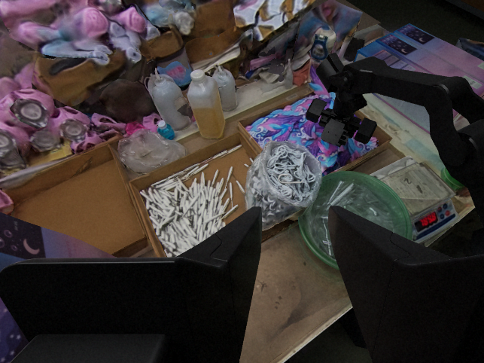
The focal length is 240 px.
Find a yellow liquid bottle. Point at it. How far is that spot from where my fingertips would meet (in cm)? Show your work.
Where the fingertips would meet: pixel (295, 217), depth ≈ 11.0 cm
Yellow liquid bottle: pixel (210, 107), depth ≈ 70.4 cm
Ahead = object depth - fingertip depth = 70.4 - 11.0 = 59.4 cm
Right of the fingertips ≈ -19.8 cm
Down from the fingertips ≈ -27.2 cm
Straight-line distance = sqrt(ahead^2 + right^2 + down^2) = sqrt(59.4^2 + (-19.8)^2 + (-27.2)^2) = 68.3 cm
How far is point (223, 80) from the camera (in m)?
0.806
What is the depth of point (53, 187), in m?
0.733
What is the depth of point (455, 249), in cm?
134.8
